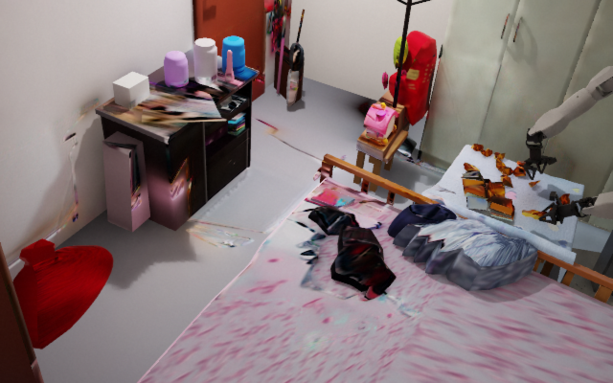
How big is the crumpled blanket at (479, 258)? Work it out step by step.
Physical span ~ 56.5 cm
Edges: (403, 228), (525, 276)
Apparent span = sqrt((525 - 403)**2 + (276 - 228)**2) = 131 px
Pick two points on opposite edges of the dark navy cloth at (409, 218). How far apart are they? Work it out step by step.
Physical span ~ 28.9 cm
Edges: (389, 225), (448, 207)
Apparent span = sqrt((448 - 389)**2 + (225 - 207)**2) = 62 px
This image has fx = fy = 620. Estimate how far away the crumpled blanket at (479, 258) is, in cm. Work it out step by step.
Depth = focal length * physical span / apparent span = 620 * 56.5 / 131 = 267.4 cm
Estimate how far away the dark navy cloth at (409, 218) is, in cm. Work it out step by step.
Depth = focal length * physical span / apparent span = 620 * 28.9 / 62 = 289.0 cm
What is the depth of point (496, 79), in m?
3.67
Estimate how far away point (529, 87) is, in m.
3.59
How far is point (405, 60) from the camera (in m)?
3.79
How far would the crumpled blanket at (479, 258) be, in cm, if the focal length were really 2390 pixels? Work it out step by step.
Depth = focal length * physical span / apparent span = 2390 * 56.5 / 131 = 1030.8 cm
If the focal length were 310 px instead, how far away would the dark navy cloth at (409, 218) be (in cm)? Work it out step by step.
Depth = focal length * physical span / apparent span = 310 * 28.9 / 62 = 144.5 cm
